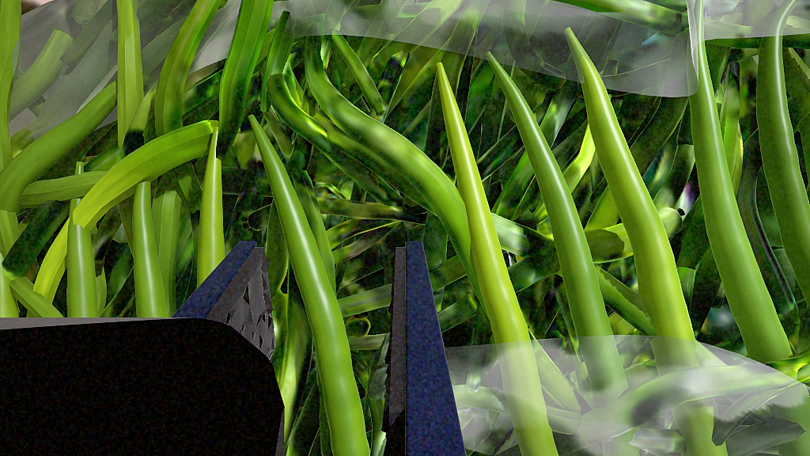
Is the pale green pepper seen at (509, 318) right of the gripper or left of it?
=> I'd say right.
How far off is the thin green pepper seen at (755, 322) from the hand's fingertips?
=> 14.5 cm, roughly.
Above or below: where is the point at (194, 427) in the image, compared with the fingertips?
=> In the image, the point at (194, 427) is below the fingertips.
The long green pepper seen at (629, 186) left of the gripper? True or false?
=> False.
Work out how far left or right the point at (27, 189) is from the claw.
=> Best guess: 13.0 cm left.
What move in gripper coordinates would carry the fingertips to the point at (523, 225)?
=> Move 6.2 cm right, 1.5 cm down and 8.5 cm forward.
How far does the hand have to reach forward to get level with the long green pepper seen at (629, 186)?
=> 6.8 cm from the fingertips.
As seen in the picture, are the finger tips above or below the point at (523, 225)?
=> In the picture, the finger tips are below the point at (523, 225).
